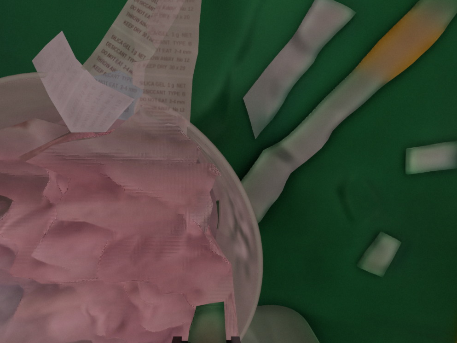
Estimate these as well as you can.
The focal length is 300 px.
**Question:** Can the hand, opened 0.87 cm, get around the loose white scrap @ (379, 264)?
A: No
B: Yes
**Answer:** A

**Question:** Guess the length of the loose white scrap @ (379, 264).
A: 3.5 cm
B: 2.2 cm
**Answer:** A

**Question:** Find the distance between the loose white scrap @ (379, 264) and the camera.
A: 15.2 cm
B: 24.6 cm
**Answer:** B

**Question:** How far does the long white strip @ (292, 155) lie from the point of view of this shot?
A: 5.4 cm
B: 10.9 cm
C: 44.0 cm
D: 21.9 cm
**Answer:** D

